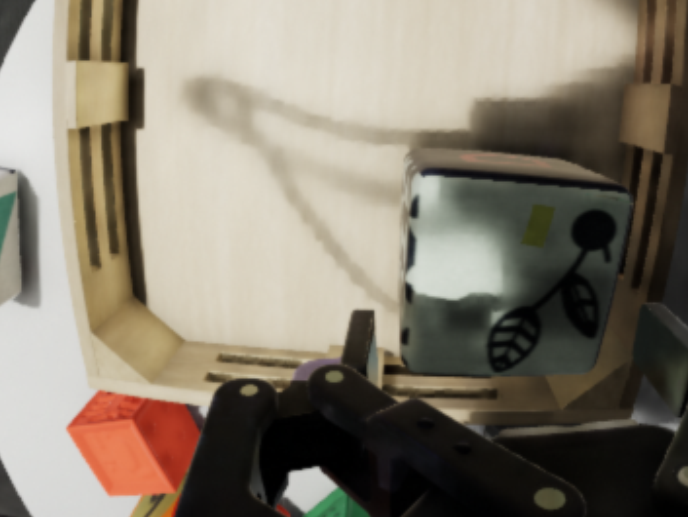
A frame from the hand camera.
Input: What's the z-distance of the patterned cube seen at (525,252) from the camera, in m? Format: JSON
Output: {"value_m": 0.171}
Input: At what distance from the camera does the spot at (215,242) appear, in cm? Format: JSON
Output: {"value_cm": 26.8}
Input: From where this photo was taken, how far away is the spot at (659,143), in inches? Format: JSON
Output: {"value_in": 7.3}
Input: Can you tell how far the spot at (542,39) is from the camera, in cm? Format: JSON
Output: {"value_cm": 21.7}
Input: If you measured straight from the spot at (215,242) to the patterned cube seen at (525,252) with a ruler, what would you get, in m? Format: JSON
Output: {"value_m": 0.163}
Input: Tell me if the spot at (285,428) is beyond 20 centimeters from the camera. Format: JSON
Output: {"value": false}
